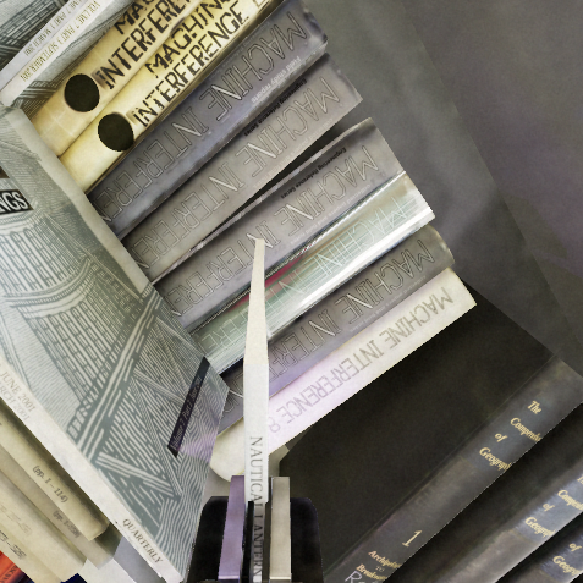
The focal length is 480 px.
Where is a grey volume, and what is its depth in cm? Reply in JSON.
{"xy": [161, 234], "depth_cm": 34.8}
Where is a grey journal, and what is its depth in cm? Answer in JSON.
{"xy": [94, 400], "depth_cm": 21.4}
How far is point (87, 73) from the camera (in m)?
0.32
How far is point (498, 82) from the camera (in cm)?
36.2
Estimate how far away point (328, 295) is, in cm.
36.1
